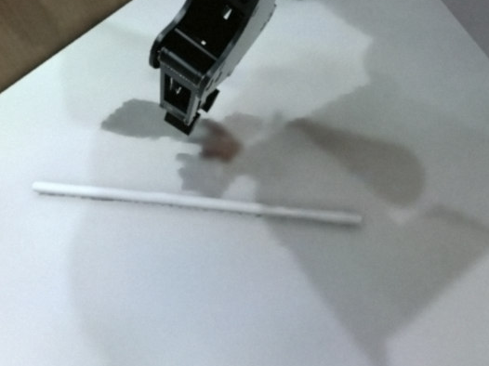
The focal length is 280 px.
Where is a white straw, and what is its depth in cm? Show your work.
Position in the image: (219, 205)
Edge pixels: (32, 185), (361, 219)
Apparent size = sqrt((361 - 32)^2 + (219 - 185)^2) = 331 px
True size ≈ 21.4 cm
Distance = focal length * true size / apparent size = 280 * 21.4 / 331 = 18.1 cm
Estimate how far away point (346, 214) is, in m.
0.17
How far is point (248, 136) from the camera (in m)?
0.23
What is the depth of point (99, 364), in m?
0.12
